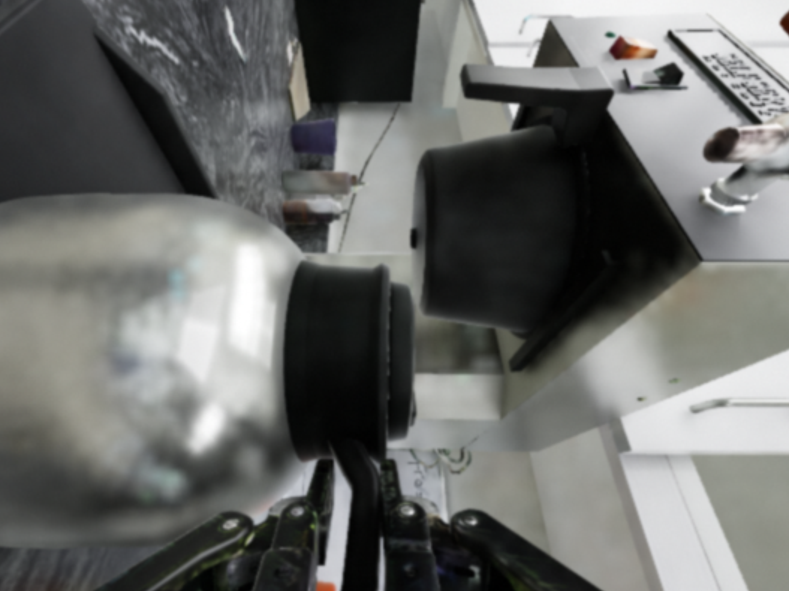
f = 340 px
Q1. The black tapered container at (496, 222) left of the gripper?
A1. No

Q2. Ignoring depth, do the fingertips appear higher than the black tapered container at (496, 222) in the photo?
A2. No.

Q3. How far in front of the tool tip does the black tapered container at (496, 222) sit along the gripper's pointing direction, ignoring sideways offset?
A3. 5.8 centimeters along the approach axis.

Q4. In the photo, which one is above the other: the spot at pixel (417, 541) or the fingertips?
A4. In the photo, the fingertips are above the spot at pixel (417, 541).

